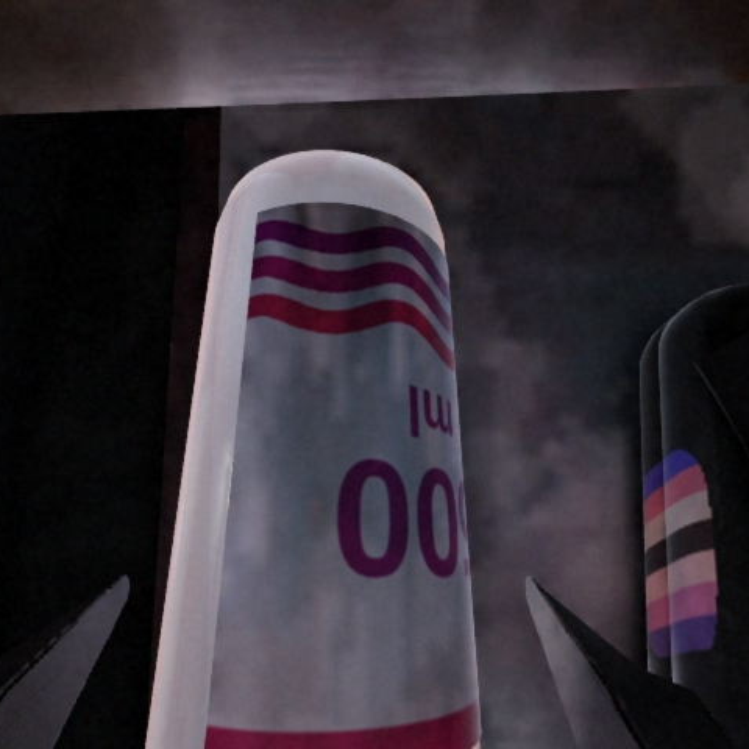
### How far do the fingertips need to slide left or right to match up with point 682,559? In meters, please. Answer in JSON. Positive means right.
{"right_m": 0.081}

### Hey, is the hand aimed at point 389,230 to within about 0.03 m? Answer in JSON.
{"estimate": false}

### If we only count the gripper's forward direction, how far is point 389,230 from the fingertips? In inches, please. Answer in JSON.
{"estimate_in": 0.7}

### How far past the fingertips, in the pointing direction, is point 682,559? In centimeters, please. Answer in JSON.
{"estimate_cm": 0.6}

